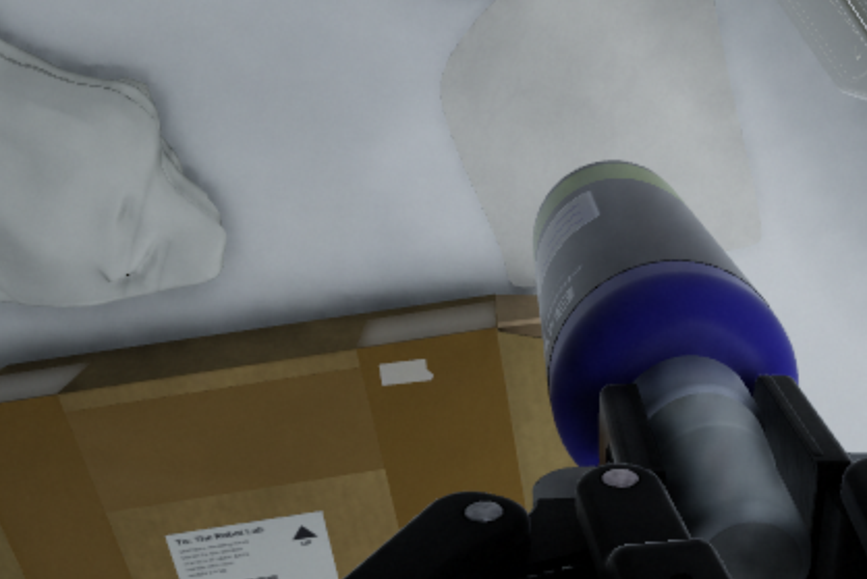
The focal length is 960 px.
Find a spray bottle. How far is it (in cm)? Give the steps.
Location: (631, 270)
Edge pixels: (541, 335), (729, 258)
Size in pixels = √((729 - 541)² + (335 - 258)²) = 203 px
Actual size ≈ 4.3 cm
Distance from the camera = focal length × actual size / size in pixels = 960 × 4.3 / 203 = 20.3 cm
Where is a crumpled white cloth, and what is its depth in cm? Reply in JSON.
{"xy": [40, 154], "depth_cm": 39.9}
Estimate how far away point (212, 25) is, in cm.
41.9
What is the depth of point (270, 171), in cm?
44.5
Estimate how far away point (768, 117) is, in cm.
45.2
